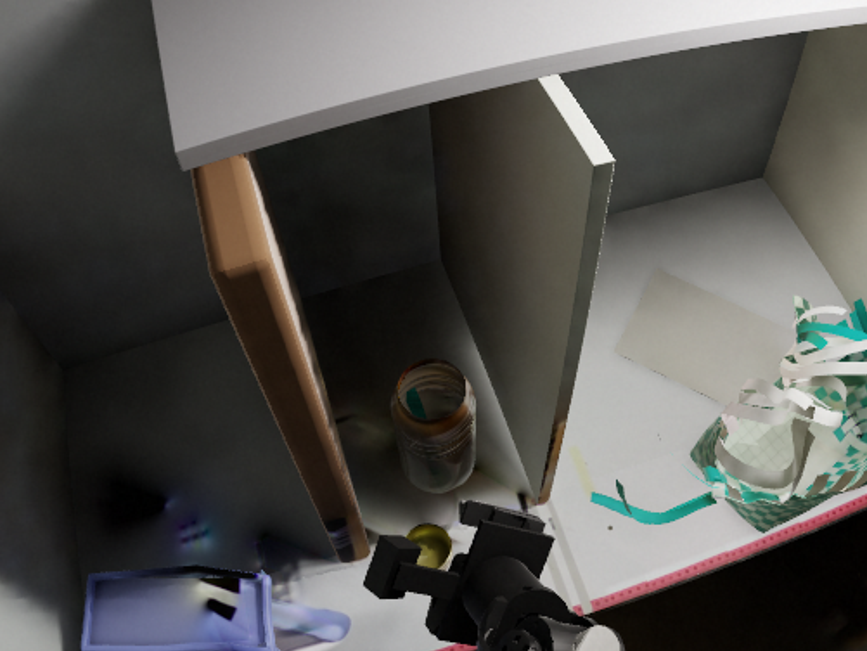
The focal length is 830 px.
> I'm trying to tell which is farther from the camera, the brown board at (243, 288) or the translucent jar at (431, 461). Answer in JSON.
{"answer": "translucent jar"}
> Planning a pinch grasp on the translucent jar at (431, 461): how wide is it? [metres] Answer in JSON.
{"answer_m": 0.083}
